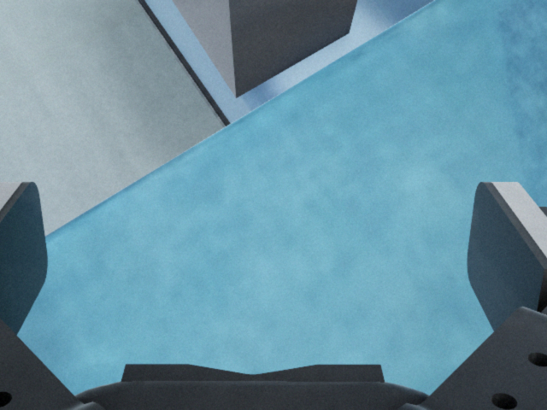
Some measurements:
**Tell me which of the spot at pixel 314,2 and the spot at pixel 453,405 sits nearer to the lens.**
spot at pixel 453,405

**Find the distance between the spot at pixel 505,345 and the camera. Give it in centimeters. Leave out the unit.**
8.2

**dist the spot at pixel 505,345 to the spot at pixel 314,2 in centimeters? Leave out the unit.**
62.0

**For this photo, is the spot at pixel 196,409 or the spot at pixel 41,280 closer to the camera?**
spot at pixel 196,409

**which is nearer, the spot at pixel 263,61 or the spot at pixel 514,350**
spot at pixel 514,350

